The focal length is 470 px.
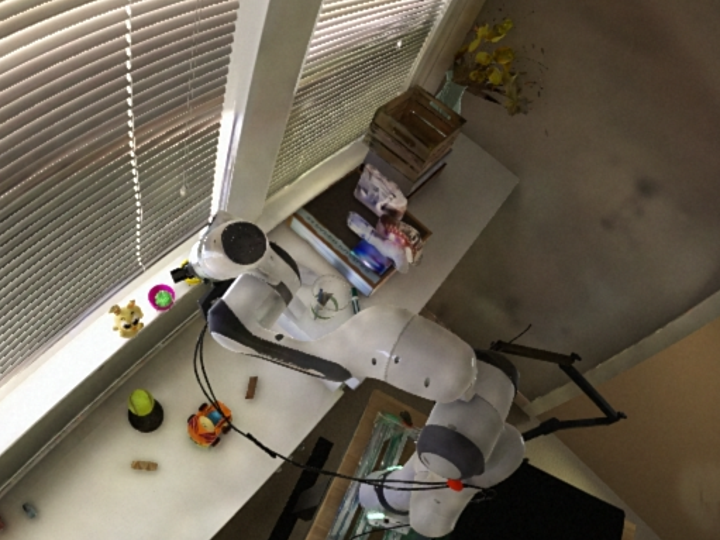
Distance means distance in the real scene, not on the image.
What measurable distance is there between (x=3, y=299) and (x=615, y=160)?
5.722 feet

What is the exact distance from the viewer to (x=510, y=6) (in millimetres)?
1380

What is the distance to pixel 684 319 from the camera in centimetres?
158.5

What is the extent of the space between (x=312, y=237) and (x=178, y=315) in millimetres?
403

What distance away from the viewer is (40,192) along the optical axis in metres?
0.486

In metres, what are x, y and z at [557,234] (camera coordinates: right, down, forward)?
(0.798, -0.152, 1.801)

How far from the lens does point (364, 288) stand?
120.7cm

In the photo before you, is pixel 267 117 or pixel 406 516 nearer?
pixel 267 117

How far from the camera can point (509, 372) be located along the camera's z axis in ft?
2.269

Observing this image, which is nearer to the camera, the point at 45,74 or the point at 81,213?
the point at 45,74

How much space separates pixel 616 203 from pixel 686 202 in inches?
10.73

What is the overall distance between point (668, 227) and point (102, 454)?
6.327 ft

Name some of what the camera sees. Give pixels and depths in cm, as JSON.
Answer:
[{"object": "wooden crate", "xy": [395, 116], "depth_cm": 142.3}, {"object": "cream toy rabbit", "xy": [126, 329], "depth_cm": 82.3}, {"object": "shallow box", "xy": [316, 216], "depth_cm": 124.8}, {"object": "vase", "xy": [452, 93], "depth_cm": 158.7}, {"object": "orange toy car", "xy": [212, 423], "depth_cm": 105.6}, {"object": "clear plastic cup", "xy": [323, 313], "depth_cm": 108.2}]

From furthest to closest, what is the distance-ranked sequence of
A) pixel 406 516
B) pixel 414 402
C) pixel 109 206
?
pixel 414 402 → pixel 406 516 → pixel 109 206

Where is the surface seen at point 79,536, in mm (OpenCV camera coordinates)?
(-658, 625, 850)

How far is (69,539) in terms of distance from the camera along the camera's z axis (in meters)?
0.837

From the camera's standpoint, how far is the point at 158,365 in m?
1.152

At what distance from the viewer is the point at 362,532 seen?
3.727ft
